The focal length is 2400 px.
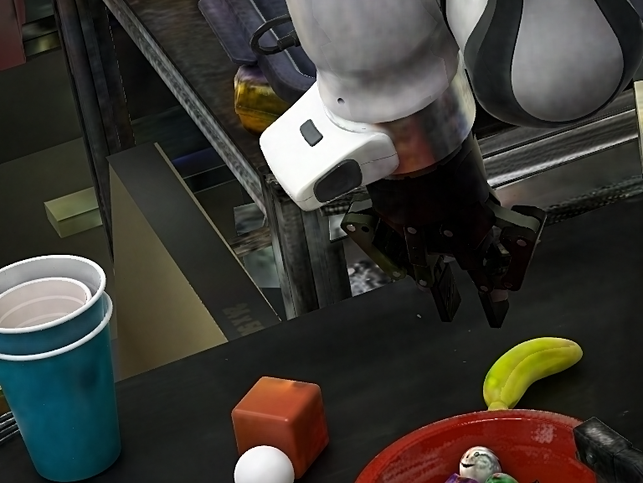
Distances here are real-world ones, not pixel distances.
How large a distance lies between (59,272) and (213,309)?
32.2cm

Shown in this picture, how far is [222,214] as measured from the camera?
11.418 feet

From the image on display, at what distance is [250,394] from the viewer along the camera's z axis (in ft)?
5.337

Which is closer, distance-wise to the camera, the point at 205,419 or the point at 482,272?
the point at 482,272

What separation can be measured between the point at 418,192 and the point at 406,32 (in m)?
0.130

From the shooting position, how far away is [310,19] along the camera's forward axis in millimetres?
1365

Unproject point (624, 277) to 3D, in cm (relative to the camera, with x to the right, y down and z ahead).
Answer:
(22.3, 2.7, 177.3)

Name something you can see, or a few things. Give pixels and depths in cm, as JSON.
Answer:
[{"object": "yellow banana", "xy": [552, 356], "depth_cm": 166.3}, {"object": "teal cup", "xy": [58, 395], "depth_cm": 161.4}]

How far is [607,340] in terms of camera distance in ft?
5.592

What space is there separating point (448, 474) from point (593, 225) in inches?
14.11

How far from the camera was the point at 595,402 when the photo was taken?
1.641 meters

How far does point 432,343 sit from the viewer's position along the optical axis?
174.0 centimetres

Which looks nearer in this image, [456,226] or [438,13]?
[438,13]

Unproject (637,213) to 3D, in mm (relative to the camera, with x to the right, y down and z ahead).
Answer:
(243, -22, 1851)

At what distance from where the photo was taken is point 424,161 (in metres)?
1.436

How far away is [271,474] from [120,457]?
148 millimetres

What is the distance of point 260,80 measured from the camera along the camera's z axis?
6.112ft
